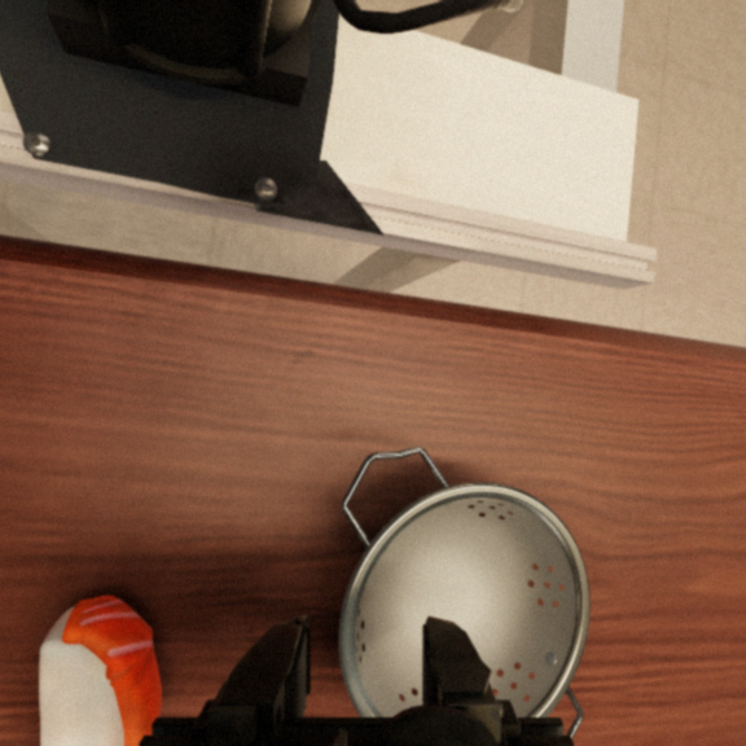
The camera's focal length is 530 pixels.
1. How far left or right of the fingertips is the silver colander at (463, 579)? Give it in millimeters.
38 mm right.
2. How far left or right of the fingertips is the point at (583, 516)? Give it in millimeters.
98 mm right.
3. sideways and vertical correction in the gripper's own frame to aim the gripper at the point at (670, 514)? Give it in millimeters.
147 mm right and 22 mm up.
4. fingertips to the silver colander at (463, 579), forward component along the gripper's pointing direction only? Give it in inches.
1.9 in.
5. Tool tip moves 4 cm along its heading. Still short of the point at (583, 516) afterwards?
Yes.
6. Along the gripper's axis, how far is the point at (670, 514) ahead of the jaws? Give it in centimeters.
9.3 cm.
